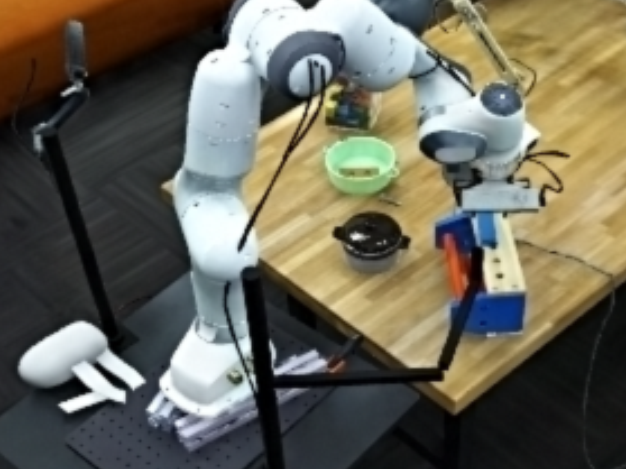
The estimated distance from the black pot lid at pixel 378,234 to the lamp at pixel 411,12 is 44cm.
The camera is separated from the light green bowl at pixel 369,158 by 262cm.
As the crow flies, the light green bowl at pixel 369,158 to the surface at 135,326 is 70cm.
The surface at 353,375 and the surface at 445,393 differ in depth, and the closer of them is the surface at 353,375.
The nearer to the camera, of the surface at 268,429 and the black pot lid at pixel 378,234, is the surface at 268,429.
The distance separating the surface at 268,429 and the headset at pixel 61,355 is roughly 56cm.
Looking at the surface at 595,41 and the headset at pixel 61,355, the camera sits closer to the headset at pixel 61,355.
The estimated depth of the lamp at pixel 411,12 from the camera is 227cm.
